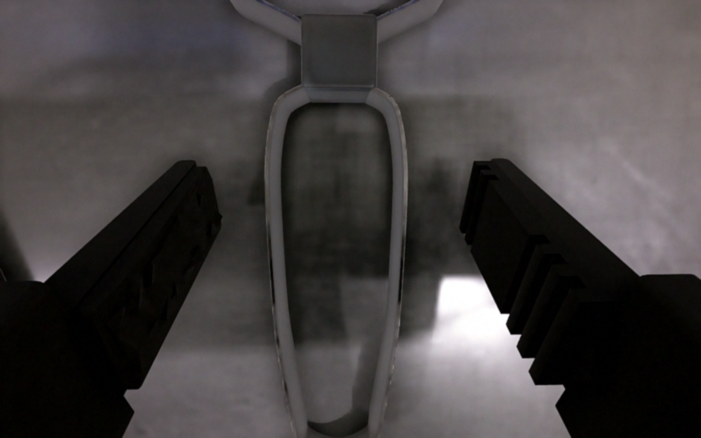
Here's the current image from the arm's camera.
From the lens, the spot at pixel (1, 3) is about 3.0in away.
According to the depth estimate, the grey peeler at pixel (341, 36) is 2.6in from the camera.
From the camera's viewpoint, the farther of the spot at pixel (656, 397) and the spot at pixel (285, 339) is the spot at pixel (285, 339).
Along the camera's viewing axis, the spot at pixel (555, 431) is 3.7in out.
